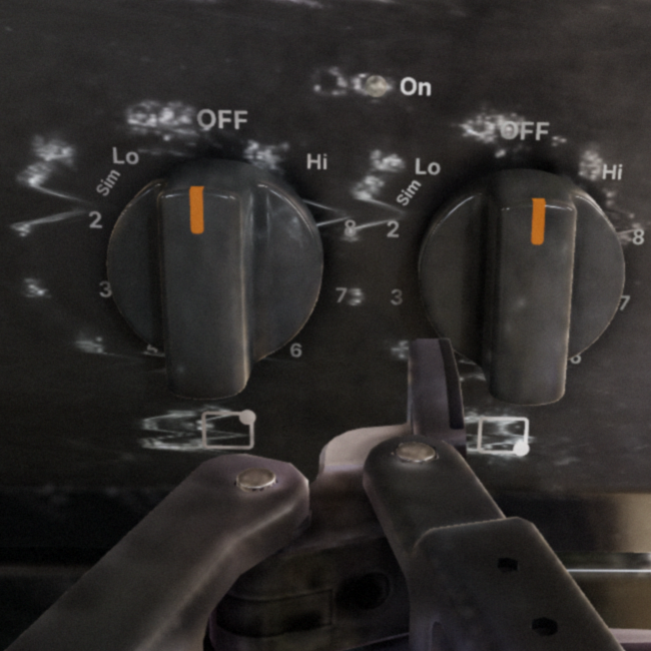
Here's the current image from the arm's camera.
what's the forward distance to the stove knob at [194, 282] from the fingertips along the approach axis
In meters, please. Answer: Around 0.055 meters.
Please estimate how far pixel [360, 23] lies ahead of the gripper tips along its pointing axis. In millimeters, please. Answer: Around 91 millimeters.
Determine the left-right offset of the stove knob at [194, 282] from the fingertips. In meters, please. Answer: Left by 0.073 meters.
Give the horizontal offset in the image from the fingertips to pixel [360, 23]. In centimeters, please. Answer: Left by 3.8 centimeters.
